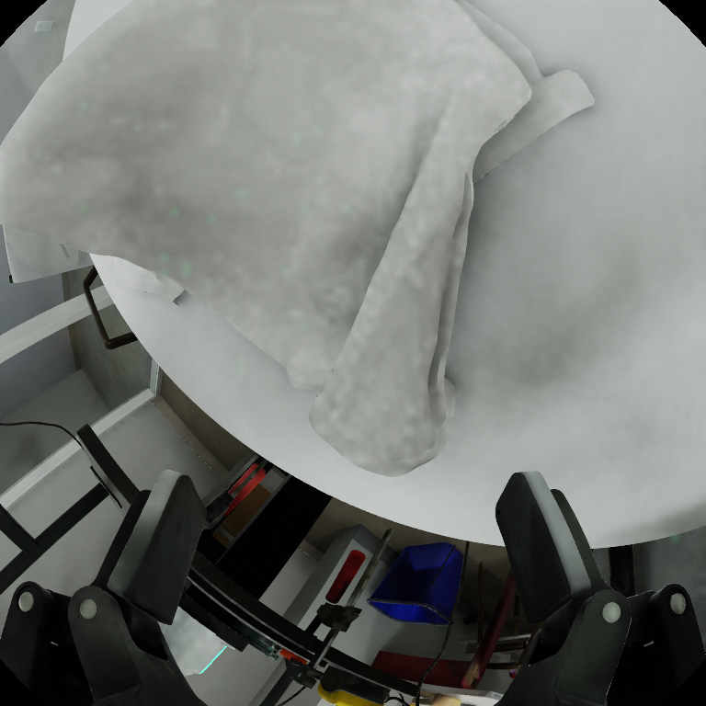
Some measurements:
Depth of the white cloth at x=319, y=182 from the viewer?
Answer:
Approximately 10.1 cm.
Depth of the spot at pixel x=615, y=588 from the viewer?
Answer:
Approximately 21.3 cm.
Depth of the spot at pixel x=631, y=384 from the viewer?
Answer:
Approximately 10.5 cm.
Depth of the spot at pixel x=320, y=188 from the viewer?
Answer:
Approximately 10.3 cm.
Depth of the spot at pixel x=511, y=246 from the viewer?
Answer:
Approximately 10.9 cm.
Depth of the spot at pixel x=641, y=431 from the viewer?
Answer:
Approximately 10.9 cm.
